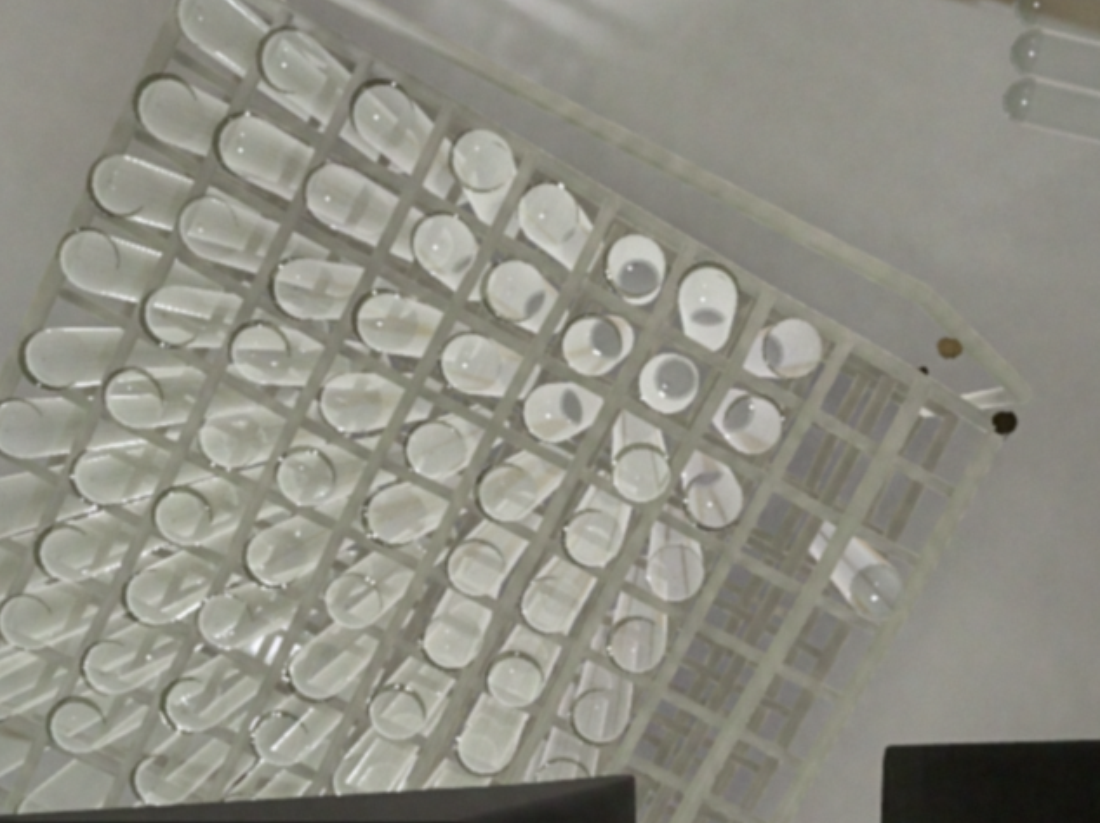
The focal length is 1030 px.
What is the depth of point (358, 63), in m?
0.194
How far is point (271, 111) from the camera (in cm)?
19.7
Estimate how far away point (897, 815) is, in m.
0.099
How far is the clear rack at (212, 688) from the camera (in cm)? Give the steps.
Physical size ~ 17.7 cm
Opposite edges: (3, 364), (816, 774)
Size in the image = sqrt((816 - 3)**2 + (774 - 364)**2) = 911 px
Distance = focal length * physical size / size in the image = 1030 * 17.7 / 911 = 20.0 cm
